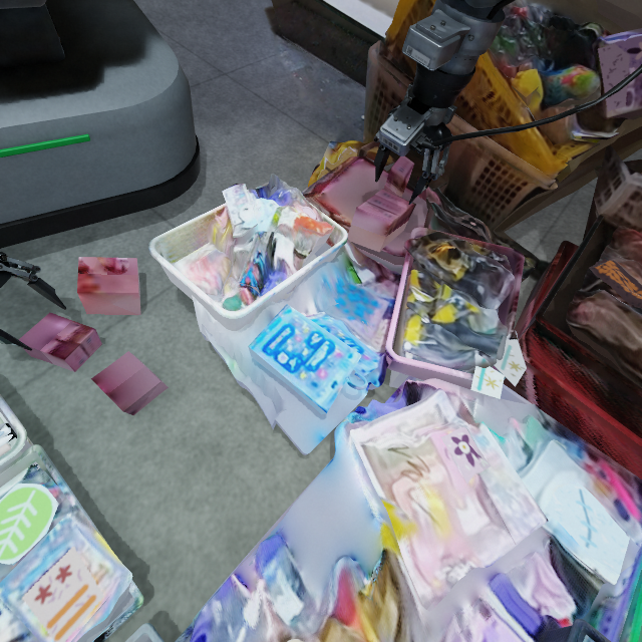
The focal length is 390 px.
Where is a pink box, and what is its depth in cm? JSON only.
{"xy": [47, 344], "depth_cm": 58.6}
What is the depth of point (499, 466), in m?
0.53
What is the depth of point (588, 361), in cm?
54.6
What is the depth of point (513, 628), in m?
0.48
